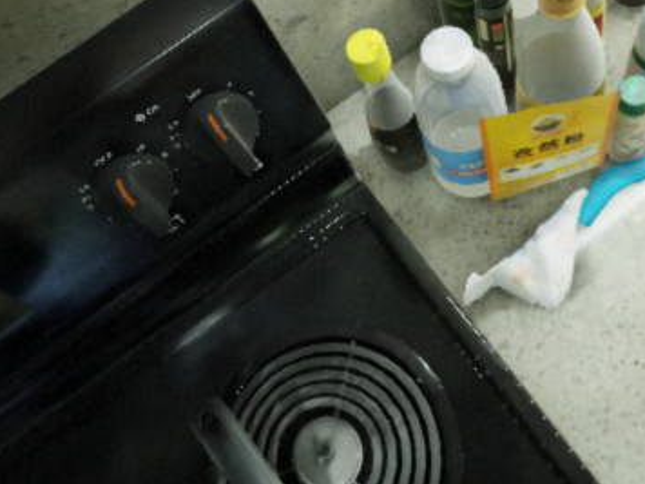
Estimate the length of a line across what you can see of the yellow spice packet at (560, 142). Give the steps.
True span: about 11.5 cm
Edge pixels: (485, 160), (612, 131)
Apparent span = sqrt((612 - 485)^2 + (160 - 131)^2) = 130 px
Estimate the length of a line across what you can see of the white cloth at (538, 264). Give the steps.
True span: about 6.4 cm
Edge pixels: (523, 246), (564, 296)
Apparent span = sqrt((564 - 523)^2 + (296 - 246)^2) = 65 px
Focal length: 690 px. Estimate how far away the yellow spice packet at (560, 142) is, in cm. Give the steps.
Distance = focal length * true span / apparent span = 690 * 11.5 / 130 = 61.0 cm
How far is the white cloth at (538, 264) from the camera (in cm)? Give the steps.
Distance = focal length * true span / apparent span = 690 * 6.4 / 65 = 67.9 cm
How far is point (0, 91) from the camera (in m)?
0.522
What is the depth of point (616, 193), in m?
0.682
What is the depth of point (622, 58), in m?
0.746
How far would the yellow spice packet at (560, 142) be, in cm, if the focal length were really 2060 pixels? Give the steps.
Distance = focal length * true span / apparent span = 2060 * 11.5 / 130 = 182.2 cm
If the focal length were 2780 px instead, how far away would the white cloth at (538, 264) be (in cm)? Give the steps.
Distance = focal length * true span / apparent span = 2780 * 6.4 / 65 = 273.7 cm
